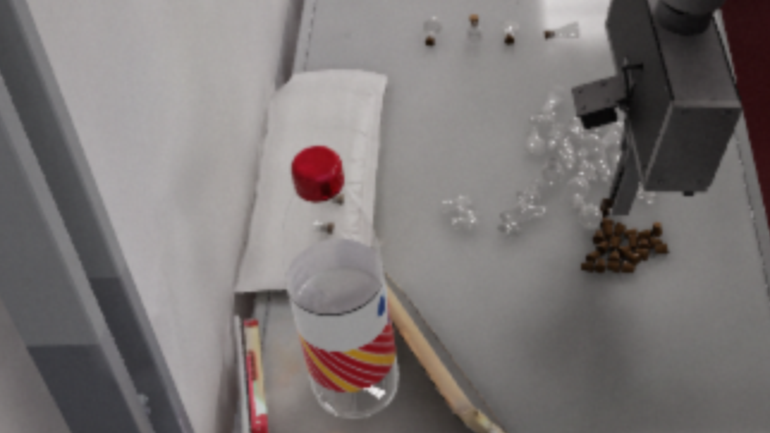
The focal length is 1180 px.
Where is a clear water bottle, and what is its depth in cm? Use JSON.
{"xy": [331, 331], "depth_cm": 75.9}
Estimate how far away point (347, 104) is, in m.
1.044
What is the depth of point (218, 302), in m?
0.884
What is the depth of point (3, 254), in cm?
48.0
